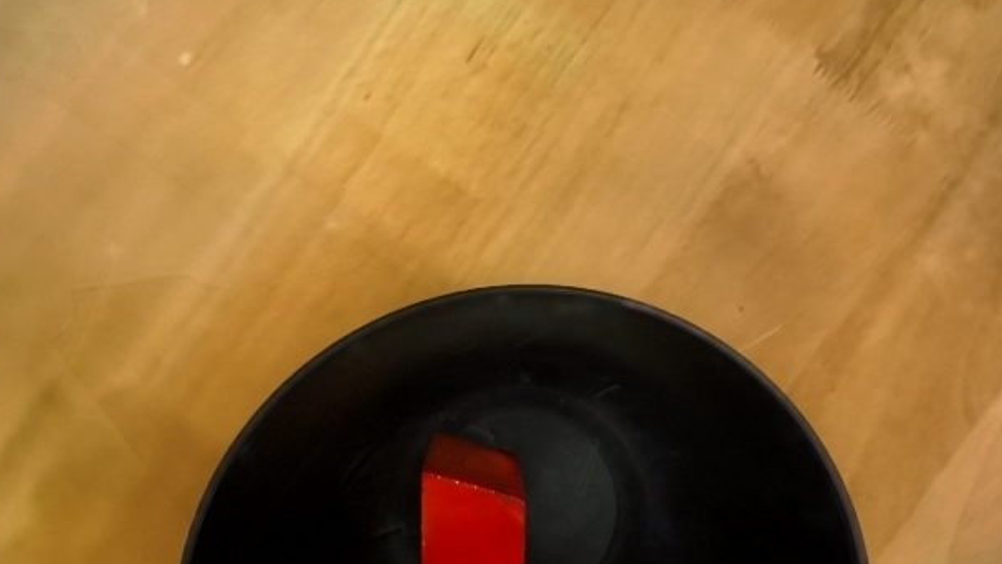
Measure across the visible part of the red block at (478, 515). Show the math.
True size ≈ 3.1 cm
Opposite edges: (421, 515), (523, 515)
Apparent size = 523 − 421 = 102 px
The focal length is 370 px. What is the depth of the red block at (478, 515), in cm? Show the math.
Depth = focal length × true size / apparent size = 370 × 3.1 / 102 = 11.2 cm
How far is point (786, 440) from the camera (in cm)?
10.0
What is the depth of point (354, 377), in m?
0.11
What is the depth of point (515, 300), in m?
0.10
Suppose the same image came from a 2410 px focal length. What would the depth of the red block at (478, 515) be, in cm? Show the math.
Depth = focal length × true size / apparent size = 2410 × 3.1 / 102 = 73.2 cm
